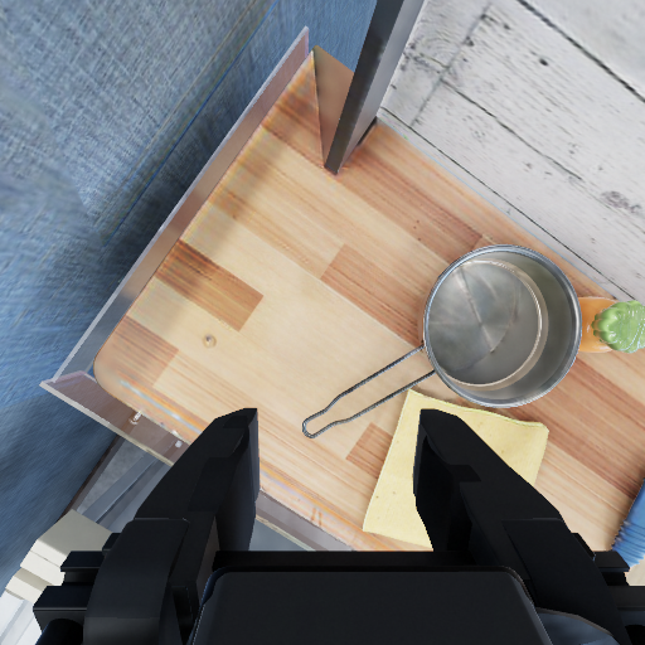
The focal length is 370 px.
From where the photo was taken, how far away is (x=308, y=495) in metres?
0.257

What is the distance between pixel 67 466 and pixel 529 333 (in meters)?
0.662

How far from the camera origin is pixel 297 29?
36.2 centimetres

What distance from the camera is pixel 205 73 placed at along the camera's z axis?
276mm

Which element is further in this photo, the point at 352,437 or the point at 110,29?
the point at 352,437

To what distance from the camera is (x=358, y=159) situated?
0.823 ft

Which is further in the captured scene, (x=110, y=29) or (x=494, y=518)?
(x=110, y=29)

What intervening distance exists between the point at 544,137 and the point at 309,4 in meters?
0.297

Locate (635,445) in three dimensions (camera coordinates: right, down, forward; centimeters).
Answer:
(22.7, 8.9, 27.0)

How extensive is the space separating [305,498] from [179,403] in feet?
0.354

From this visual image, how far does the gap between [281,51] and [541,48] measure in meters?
0.294

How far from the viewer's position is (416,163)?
0.831 ft

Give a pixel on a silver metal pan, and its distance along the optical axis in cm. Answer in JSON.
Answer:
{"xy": [523, 314], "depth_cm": 26.1}

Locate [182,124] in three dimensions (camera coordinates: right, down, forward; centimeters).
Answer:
(-10.9, -15.4, 28.8)

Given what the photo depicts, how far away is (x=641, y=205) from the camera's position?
0.589 feet

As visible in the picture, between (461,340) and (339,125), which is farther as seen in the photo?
(461,340)

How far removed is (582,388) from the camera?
266 mm

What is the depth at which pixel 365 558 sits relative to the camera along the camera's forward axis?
0.067 metres
